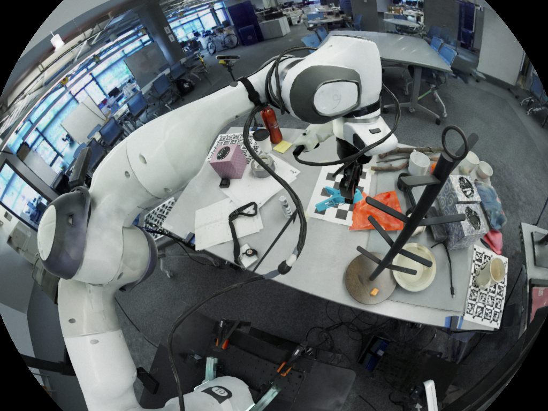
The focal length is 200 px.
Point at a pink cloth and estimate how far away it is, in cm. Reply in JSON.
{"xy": [494, 243], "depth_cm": 42.8}
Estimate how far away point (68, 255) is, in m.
0.135
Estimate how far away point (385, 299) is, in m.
0.496
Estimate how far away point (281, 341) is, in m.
1.076
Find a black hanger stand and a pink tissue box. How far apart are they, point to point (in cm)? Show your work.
Black hanger stand: pixel (357, 275), depth ≈ 56.2 cm
Pink tissue box: pixel (235, 162), depth ≈ 87.3 cm
Gap in the image plane ≈ 58.8 cm
Depth gap = 87.3 - 56.2 = 31.1 cm
Total distance = √(gap in the image plane² + depth gap²) = √(58.8² + 31.1²) = 66.5 cm
